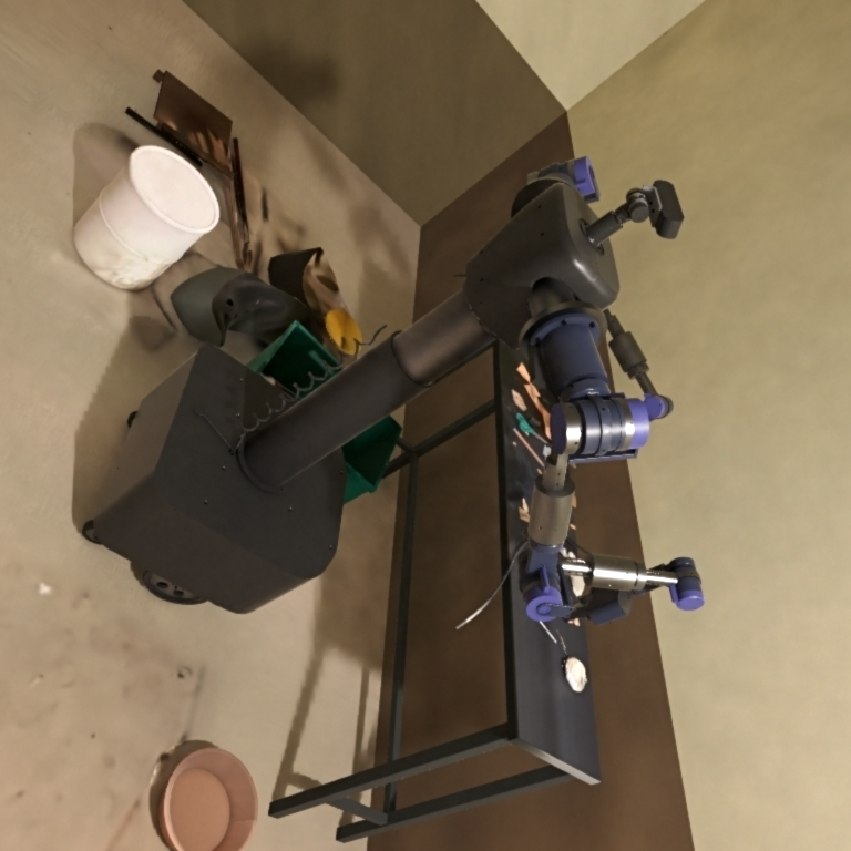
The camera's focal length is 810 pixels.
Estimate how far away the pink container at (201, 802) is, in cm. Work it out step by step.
Real span ≈ 25.8 cm
Opposite edges: (160, 799), (258, 799)
Apparent span = 258 - 160 = 98 px
Depth = focal length × real span / apparent span = 810 × 25.8 / 98 = 213.2 cm
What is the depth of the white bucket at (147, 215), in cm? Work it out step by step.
Real span ≈ 47.4 cm
Opposite edges: (100, 276), (192, 166)
Apparent span = √((192 - 100)² + (276 - 166)²) = 143 px
Depth = focal length × real span / apparent span = 810 × 47.4 / 143 = 268.5 cm
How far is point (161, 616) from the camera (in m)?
2.251
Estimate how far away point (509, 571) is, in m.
2.004
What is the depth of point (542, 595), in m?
1.603
